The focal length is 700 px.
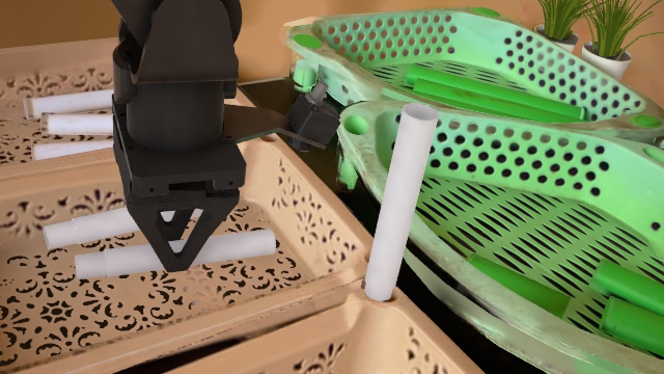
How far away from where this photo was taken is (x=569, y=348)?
15.98 inches

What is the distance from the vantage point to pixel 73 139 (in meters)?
0.608

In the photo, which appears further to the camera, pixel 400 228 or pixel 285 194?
pixel 285 194

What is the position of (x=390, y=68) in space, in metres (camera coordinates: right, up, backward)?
(0.069, 0.140, -0.822)

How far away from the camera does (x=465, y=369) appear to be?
1.264 ft

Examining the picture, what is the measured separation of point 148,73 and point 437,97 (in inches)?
16.38

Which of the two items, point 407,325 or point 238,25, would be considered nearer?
point 238,25

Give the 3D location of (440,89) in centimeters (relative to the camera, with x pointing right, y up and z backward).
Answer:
(11.5, 10.3, -74.4)

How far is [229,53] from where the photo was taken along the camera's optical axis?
0.374m

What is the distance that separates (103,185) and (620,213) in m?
0.439

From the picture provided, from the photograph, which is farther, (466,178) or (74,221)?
(466,178)

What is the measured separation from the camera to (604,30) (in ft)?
2.552

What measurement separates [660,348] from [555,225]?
0.491ft

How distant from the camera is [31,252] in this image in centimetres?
48.6

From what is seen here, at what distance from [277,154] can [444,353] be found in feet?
0.711

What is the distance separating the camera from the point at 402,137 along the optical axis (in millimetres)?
361

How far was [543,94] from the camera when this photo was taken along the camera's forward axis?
80.4 cm
